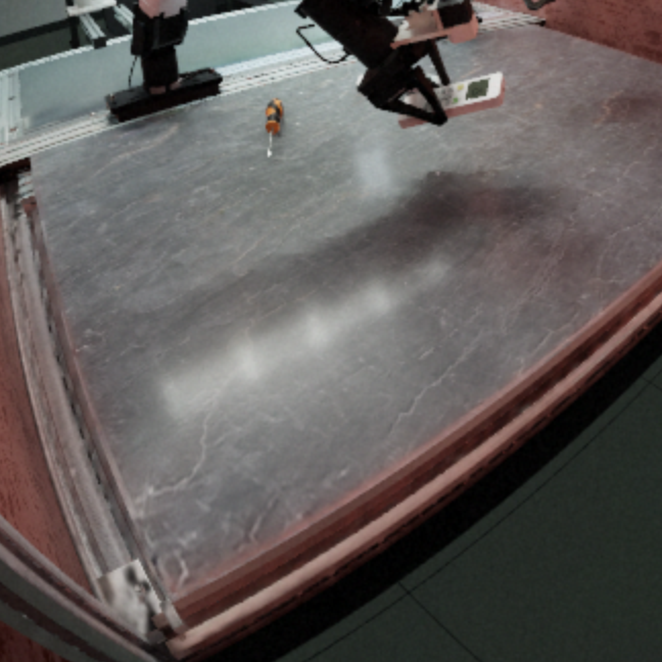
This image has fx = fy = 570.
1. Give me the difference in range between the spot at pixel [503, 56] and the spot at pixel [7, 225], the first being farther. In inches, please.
9.1 in
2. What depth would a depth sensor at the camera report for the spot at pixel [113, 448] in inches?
16.1 in
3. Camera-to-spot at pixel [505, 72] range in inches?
35.1 in
